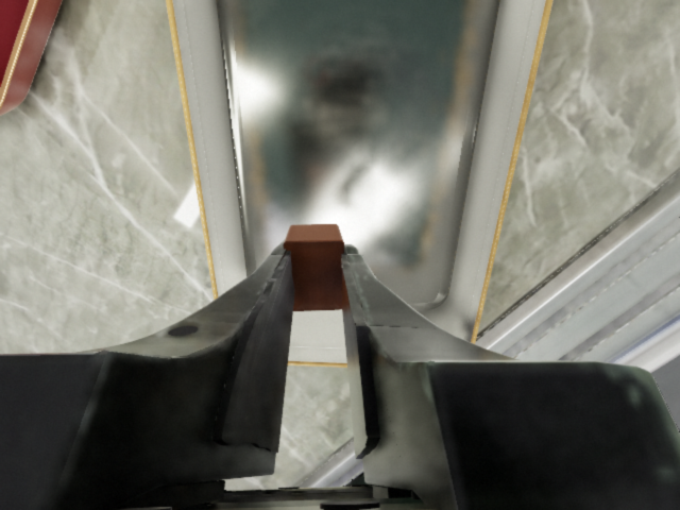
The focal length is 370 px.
- From the camera, how far is the spot at x=349, y=402? (in millimetres) Format: JSON
- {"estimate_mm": 251}
- Work out which of the spot at x=315, y=404 and the spot at x=133, y=281 is closer to the camera. Format: JSON
- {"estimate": "spot at x=133, y=281"}
- Which is the closer of the two, the spot at x=539, y=250 or the spot at x=142, y=21? Format: JSON
- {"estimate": "spot at x=142, y=21"}
- Estimate depth: the spot at x=73, y=342. (in millimetres) Format: JSON
- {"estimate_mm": 237}
